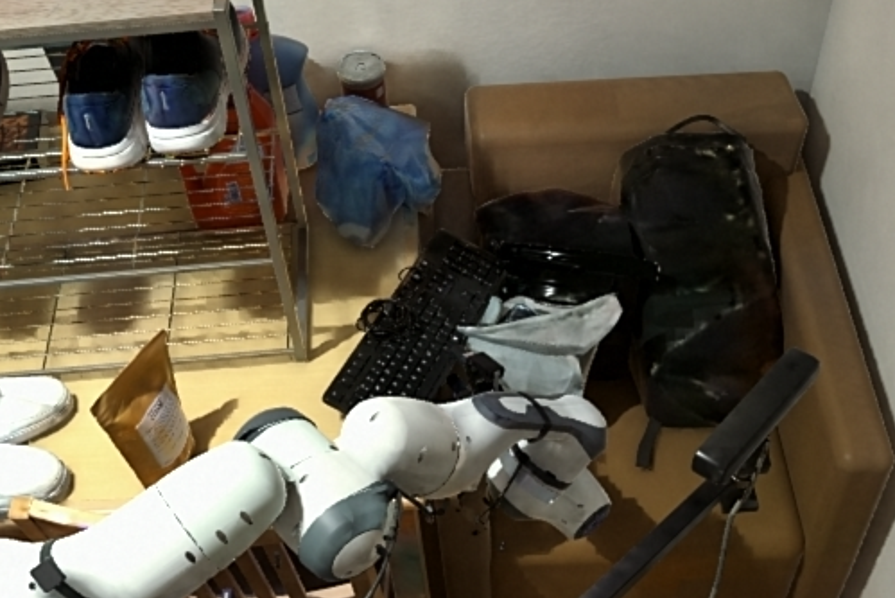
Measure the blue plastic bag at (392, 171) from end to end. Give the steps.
Actual size ≈ 21.3 cm
Opposite edges: (317, 171), (442, 171)
Apparent size = 442 - 317 = 125 px
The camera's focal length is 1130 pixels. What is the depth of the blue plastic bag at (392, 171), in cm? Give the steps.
Depth = focal length × actual size / apparent size = 1130 × 21.3 / 125 = 192.6 cm
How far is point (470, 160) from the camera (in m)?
2.055
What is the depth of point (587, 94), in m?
2.006
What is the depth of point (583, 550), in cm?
185.3
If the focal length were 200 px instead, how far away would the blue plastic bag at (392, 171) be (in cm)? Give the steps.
Depth = focal length × actual size / apparent size = 200 × 21.3 / 125 = 34.1 cm
